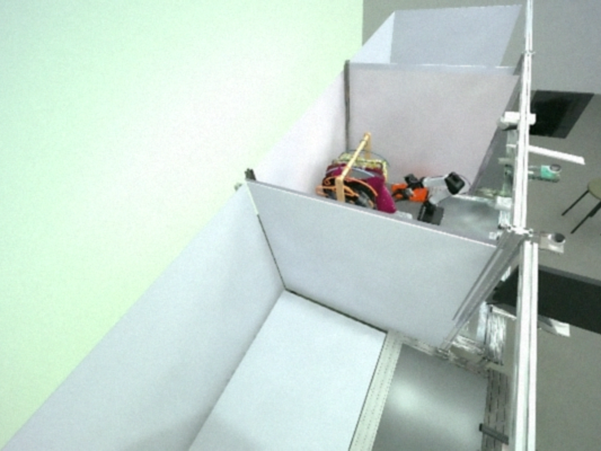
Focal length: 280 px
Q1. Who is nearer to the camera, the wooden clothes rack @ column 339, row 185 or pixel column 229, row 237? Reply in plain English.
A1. It's pixel column 229, row 237.

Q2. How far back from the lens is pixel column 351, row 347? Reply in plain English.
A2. It's about 1.59 m away.

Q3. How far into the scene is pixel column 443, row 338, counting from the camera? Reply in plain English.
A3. Roughly 1.39 m.

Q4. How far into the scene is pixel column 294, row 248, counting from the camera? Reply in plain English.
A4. Maybe 1.48 m.

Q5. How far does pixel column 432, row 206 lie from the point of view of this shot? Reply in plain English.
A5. The depth is 2.07 m.

